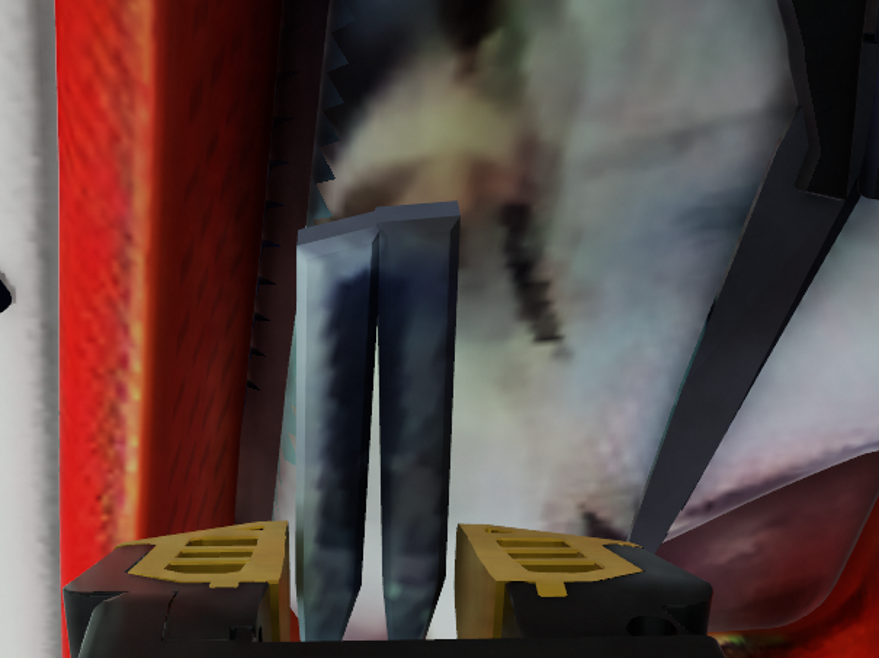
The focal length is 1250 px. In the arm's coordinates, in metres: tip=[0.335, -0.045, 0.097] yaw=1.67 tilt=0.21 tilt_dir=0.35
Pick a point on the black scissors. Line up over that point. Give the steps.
Black scissors: at (869, 111)
Spot straight below the gripper: (339, 284)
Gap right in the picture ≈ 0.120 m
Gap up in the picture ≈ 0.041 m
Picture right, in the arm's axes = (cos(yaw), sin(yaw)) = (cos(1.67), sin(1.67)) = (-0.099, 0.995)
Picture up, in the arm's axes = (-sin(yaw), cos(yaw)) = (-0.995, -0.099)
Move = gap right × picture right + gap up × picture up = 0.120 × (-0.099, 0.995) + 0.041 × (-0.995, -0.099) = (-0.053, 0.115) m
New position = tip + move = (0.335, -0.045) + (-0.053, 0.115) = (0.282, 0.070) m
Distance to move = √((-0.053)² + 0.115²) = 0.127 m
Already lined up (within 0.02 m)? 0.127 ≥ 0.02, so no
